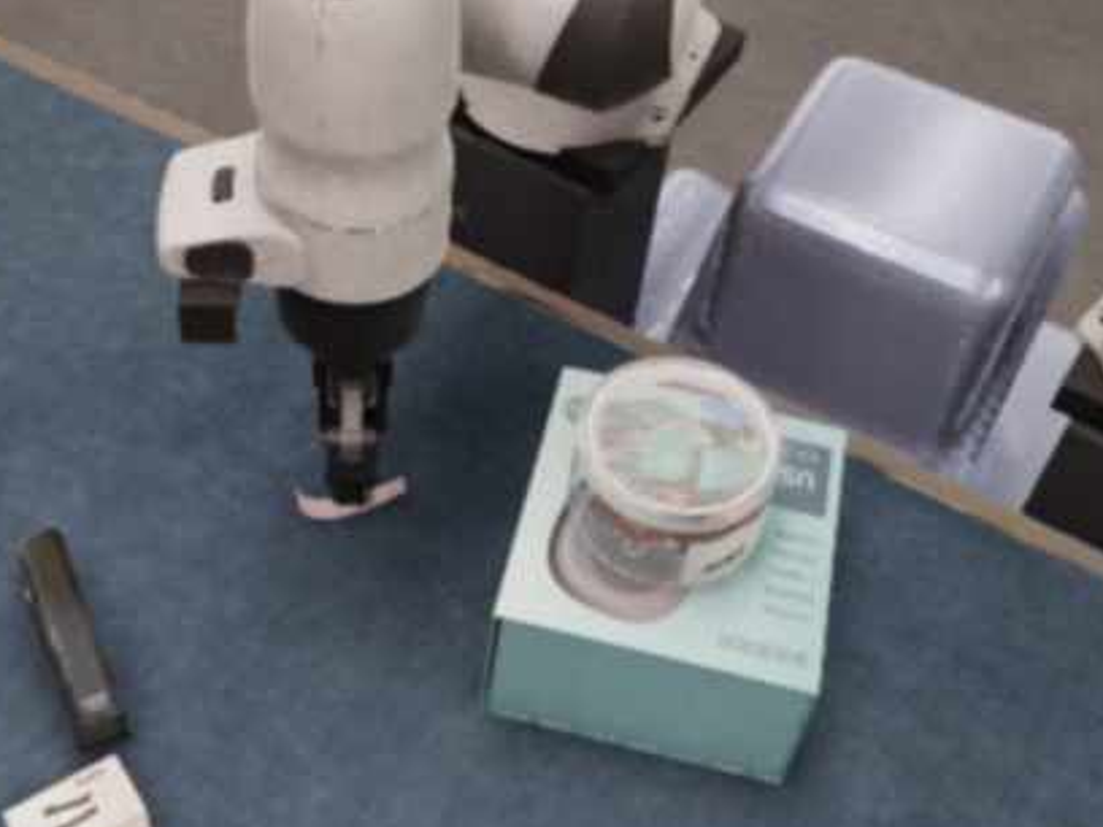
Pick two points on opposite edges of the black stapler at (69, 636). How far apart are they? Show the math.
Real span ≈ 11.9 cm
Opposite edges: (33, 535), (108, 745)
Span in pixels = √((108 - 33)² + (745 - 535)²) = 223 px
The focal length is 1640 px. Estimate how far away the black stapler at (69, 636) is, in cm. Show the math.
Distance = focal length · real span / span in pixels = 1640 · 11.9 / 223 = 87.5 cm
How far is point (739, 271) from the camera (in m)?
1.178
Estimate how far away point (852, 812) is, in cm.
86.7
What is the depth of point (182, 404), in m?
1.013
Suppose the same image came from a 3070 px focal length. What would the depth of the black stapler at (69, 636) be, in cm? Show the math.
Distance = focal length · real span / span in pixels = 3070 · 11.9 / 223 = 163.8 cm
